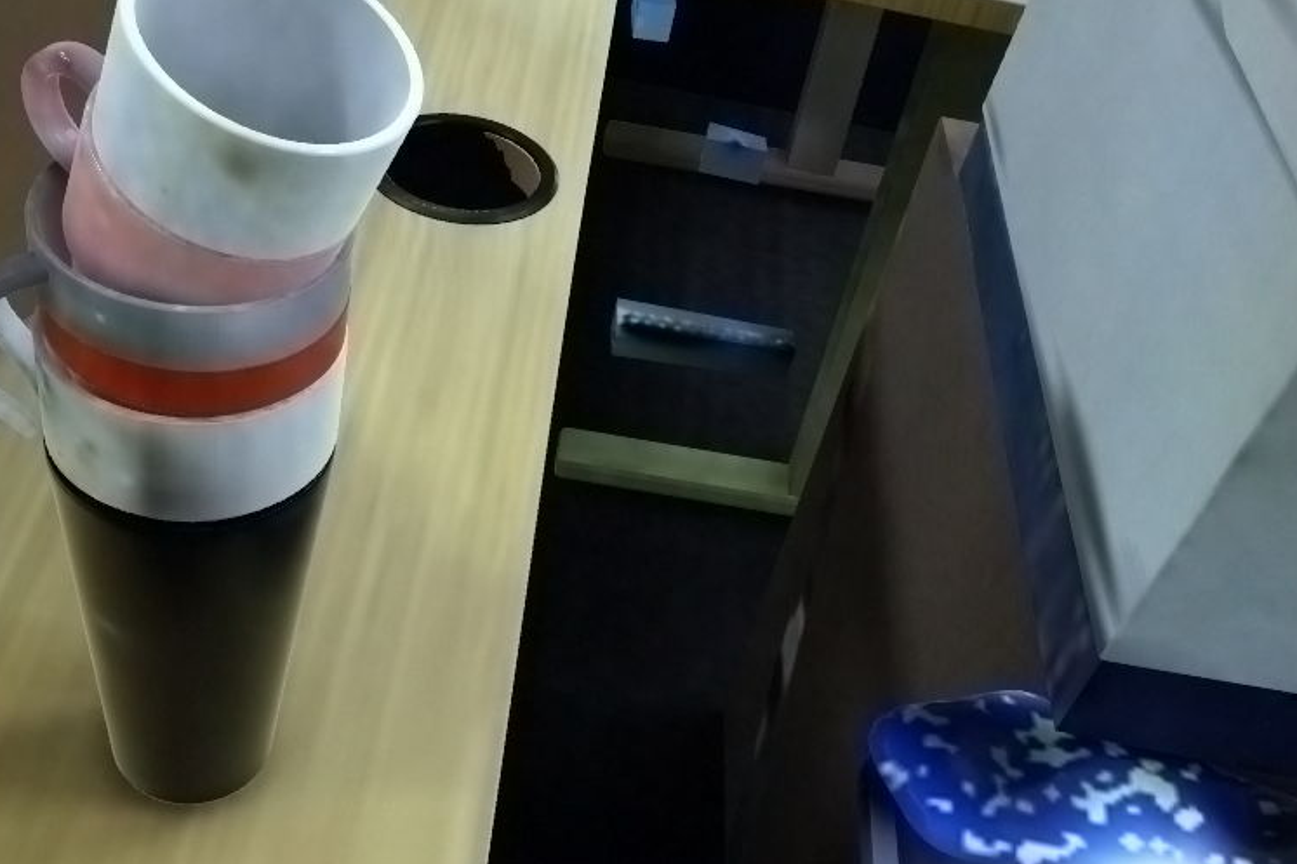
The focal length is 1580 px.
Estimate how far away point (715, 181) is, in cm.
231.9
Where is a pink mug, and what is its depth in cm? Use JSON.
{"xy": [169, 259], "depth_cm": 32.7}
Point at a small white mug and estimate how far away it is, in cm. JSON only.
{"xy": [195, 75], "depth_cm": 35.3}
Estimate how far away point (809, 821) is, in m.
1.178
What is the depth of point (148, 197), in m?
0.318
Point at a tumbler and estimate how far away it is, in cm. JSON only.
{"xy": [169, 724], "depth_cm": 44.2}
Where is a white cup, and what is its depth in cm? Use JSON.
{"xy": [209, 471], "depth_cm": 36.7}
